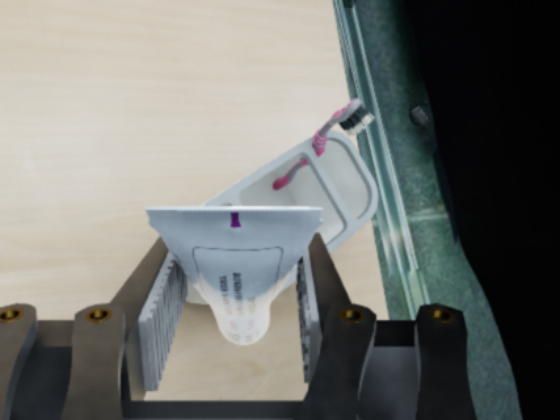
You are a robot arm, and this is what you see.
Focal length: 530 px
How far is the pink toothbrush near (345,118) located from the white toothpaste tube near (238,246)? Around 0.22 meters.
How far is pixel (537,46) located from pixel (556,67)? Around 0.07 meters.
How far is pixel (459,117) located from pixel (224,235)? Around 1.40 meters.
